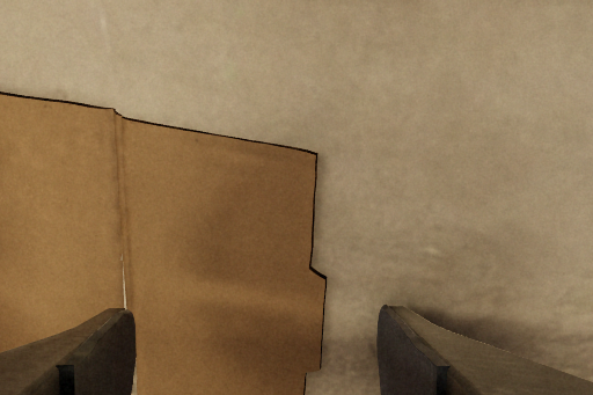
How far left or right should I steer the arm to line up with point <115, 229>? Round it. left: 4 cm
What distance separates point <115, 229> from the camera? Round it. 22 cm
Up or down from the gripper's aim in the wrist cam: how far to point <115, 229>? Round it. up: 3 cm
